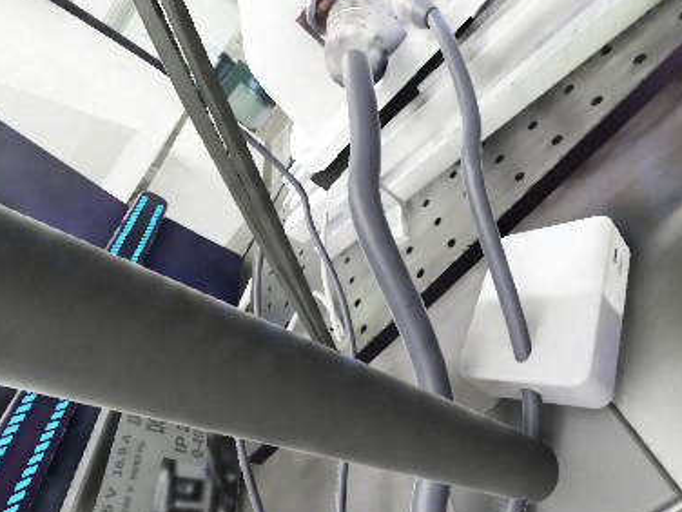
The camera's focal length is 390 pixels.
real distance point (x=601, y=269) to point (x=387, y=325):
13 centimeters
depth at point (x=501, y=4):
21 centimeters
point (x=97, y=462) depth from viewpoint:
26 centimeters
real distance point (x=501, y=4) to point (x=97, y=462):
35 centimeters
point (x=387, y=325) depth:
23 centimeters
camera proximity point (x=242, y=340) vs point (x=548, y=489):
point (x=242, y=340)
